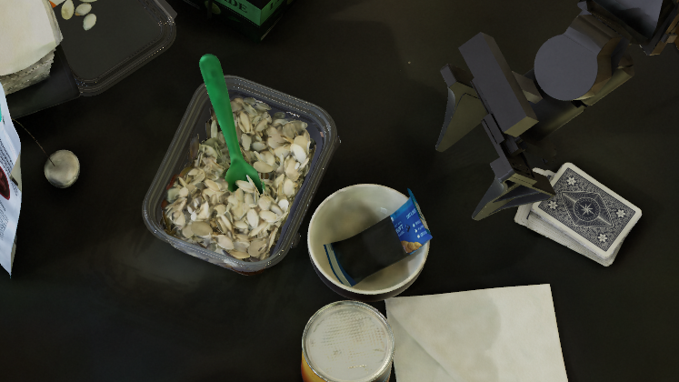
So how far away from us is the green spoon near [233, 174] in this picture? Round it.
9 feet.

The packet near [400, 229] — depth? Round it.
9 feet.

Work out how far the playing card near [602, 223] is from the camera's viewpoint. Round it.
9 feet.

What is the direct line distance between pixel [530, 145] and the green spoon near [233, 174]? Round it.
1 foot.

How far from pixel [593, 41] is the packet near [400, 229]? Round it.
1 foot.

